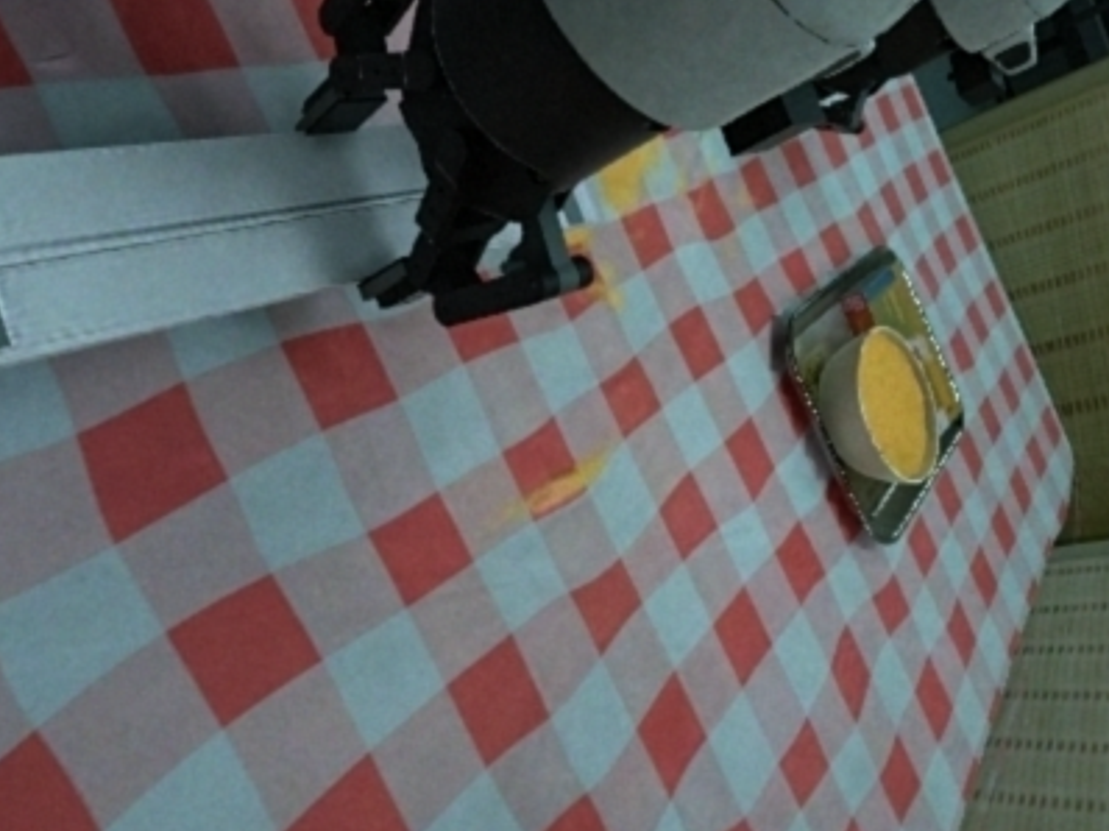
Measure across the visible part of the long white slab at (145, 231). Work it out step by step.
Real span ≈ 6.5 cm
Endpoints: (139, 145), (154, 331)
Span in pixels = √((154 - 139)² + (331 - 145)²) = 187 px
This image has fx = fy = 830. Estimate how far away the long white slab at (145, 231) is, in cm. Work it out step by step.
Distance = focal length · real span / span in pixels = 830 · 6.5 / 187 = 28.9 cm
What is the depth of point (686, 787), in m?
0.453
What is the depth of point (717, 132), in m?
0.652
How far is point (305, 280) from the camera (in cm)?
30.8
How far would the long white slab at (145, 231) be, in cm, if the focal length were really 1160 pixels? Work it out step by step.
Distance = focal length · real span / span in pixels = 1160 · 6.5 / 187 = 40.3 cm
